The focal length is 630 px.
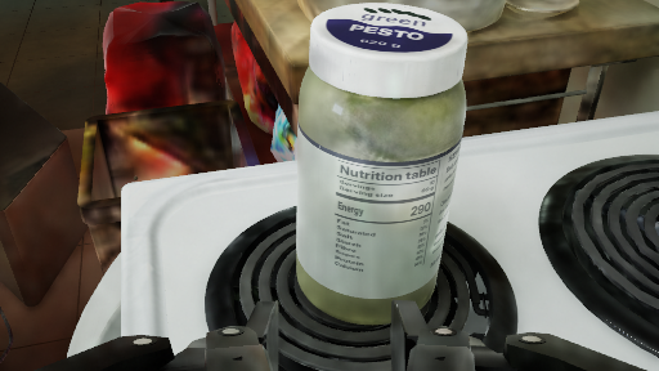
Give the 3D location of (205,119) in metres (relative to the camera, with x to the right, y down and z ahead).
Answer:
(-0.171, -0.091, 0.865)

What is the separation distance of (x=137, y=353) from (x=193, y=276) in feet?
0.94

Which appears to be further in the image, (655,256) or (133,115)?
(133,115)

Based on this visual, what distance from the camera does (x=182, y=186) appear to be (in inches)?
18.90

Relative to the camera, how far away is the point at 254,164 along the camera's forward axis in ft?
2.41

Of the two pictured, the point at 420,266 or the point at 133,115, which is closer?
the point at 420,266

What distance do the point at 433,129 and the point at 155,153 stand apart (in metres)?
0.65

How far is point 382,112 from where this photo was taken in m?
0.28

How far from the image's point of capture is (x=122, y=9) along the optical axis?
103.6 cm

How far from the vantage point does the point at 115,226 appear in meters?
0.69

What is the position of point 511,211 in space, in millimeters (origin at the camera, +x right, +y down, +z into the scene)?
(135, 20, 467)

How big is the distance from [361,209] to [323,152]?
0.03 meters

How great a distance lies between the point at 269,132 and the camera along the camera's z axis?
1.31 metres

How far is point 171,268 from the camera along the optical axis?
1.351 feet

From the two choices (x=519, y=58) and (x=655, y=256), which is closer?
(x=655, y=256)

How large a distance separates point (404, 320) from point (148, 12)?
3.212 feet

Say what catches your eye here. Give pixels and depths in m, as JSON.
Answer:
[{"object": "jar", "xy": [354, 192], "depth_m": 0.303}]

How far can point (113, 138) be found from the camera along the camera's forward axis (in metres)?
0.84
